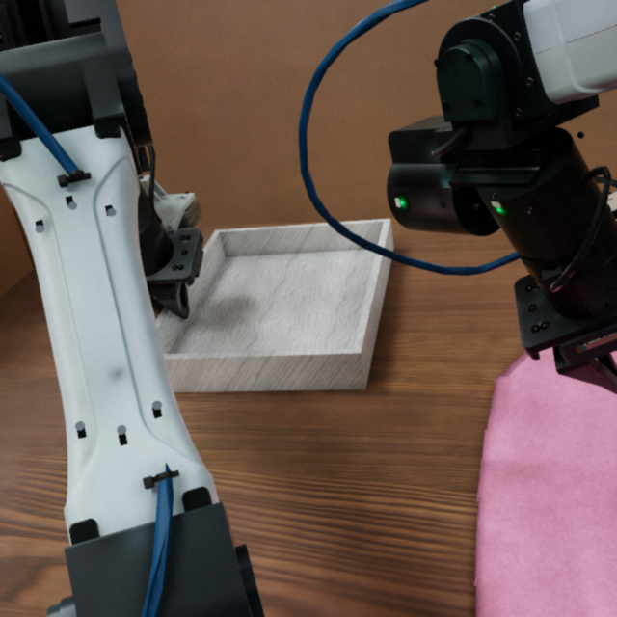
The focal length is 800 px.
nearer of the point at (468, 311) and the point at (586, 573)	the point at (586, 573)
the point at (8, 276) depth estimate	103.5 centimetres
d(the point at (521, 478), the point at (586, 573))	9.5 centimetres
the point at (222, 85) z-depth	101.8 centimetres
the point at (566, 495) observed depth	56.8 centimetres
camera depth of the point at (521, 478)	58.9 centimetres
